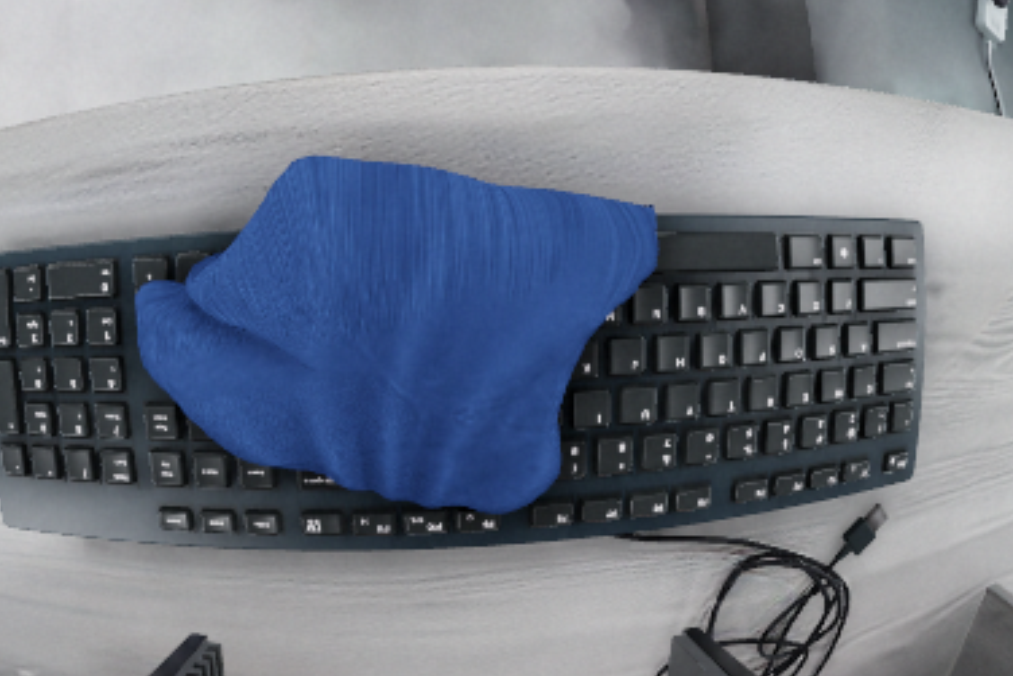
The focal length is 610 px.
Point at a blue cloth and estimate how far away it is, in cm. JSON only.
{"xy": [346, 348], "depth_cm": 20.8}
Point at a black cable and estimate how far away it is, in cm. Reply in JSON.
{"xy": [863, 526], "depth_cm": 25.6}
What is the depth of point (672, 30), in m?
0.90
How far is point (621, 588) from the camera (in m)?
0.27
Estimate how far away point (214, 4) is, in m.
0.89
